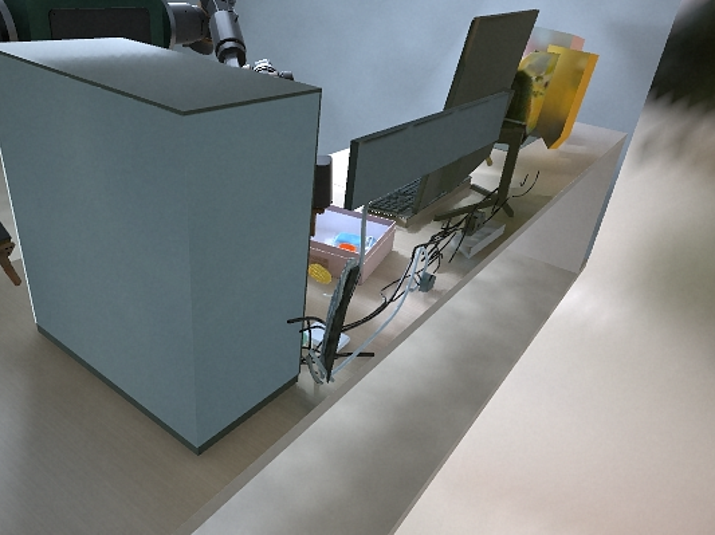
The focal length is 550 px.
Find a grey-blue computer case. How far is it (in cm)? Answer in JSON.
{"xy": [129, 209], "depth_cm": 60.0}
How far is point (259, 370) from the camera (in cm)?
74.5
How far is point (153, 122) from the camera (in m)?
0.522
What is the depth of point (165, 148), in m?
0.524
